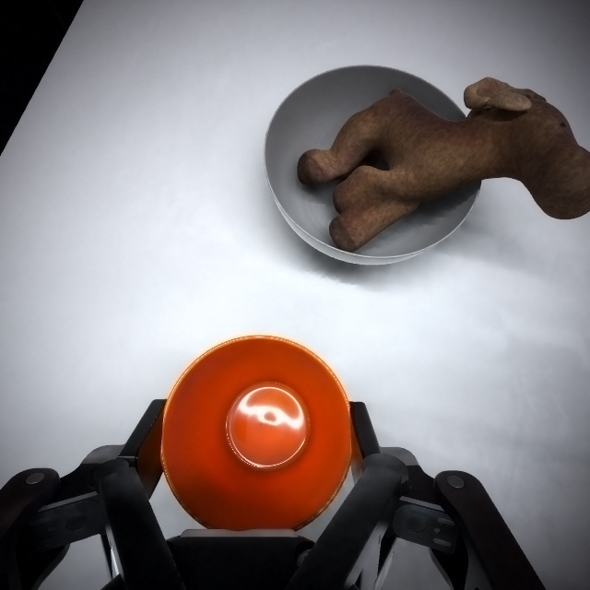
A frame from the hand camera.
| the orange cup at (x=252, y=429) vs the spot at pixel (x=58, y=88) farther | the spot at pixel (x=58, y=88) |
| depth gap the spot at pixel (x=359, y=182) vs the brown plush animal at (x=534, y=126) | 65 millimetres |
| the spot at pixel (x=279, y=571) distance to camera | 92 millimetres |
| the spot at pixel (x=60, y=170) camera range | 376 millimetres |
